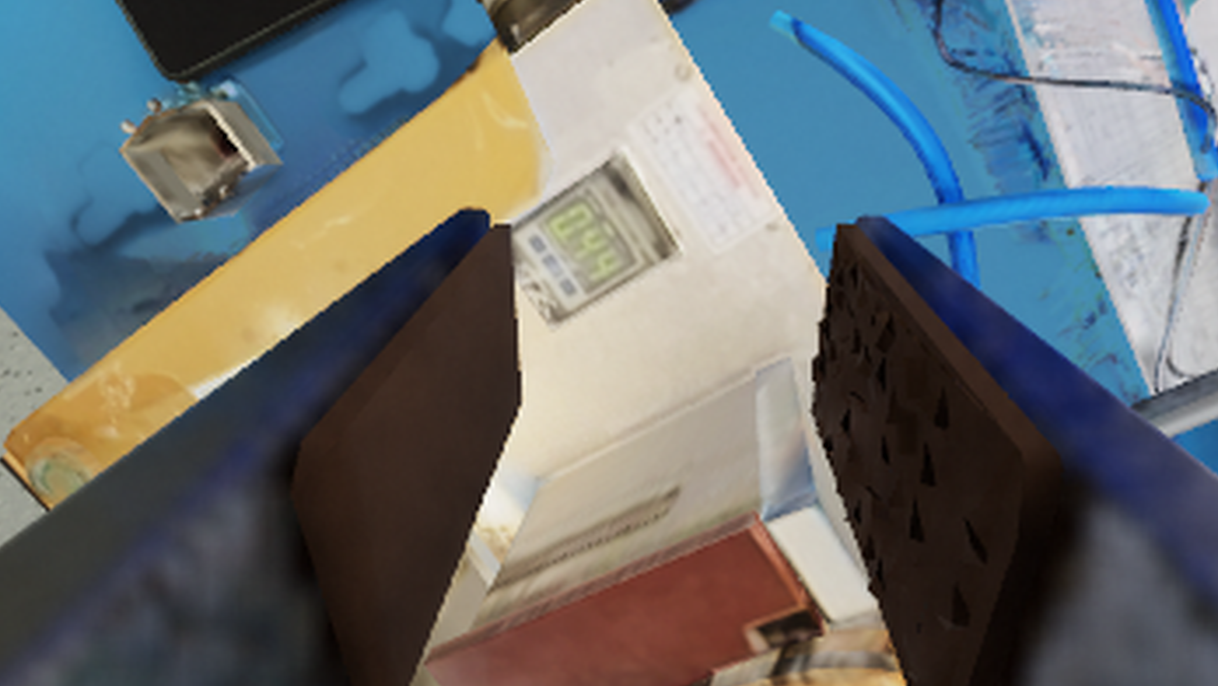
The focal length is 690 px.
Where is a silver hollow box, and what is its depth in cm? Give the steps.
Position in the image: (197, 155)
Endpoints: (150, 189), (245, 115)
Size in the image = √((245 - 150)² + (189 - 115)²) = 120 px
Real size ≈ 5.6 cm
Distance from the camera = focal length · real size / size in the image = 690 · 5.6 / 120 = 32.2 cm
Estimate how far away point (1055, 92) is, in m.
0.339
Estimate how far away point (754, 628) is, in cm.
13.9
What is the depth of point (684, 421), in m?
0.202
